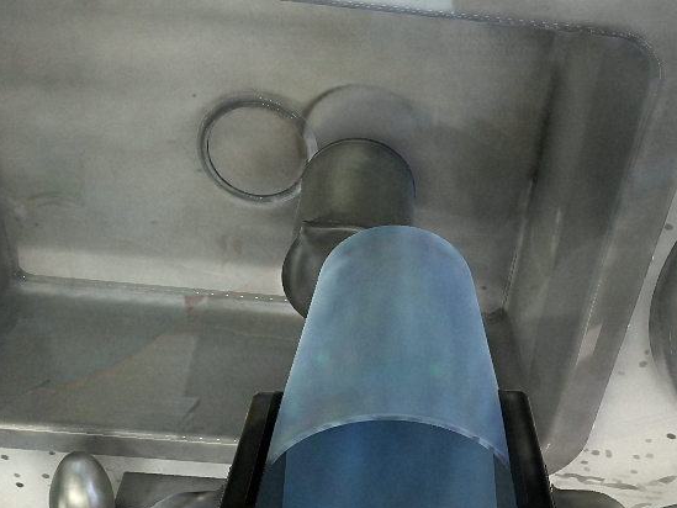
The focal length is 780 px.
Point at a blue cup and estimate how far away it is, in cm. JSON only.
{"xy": [355, 495], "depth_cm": 17.0}
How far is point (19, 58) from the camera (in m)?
0.268
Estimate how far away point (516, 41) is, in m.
0.264
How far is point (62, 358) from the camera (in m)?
0.299
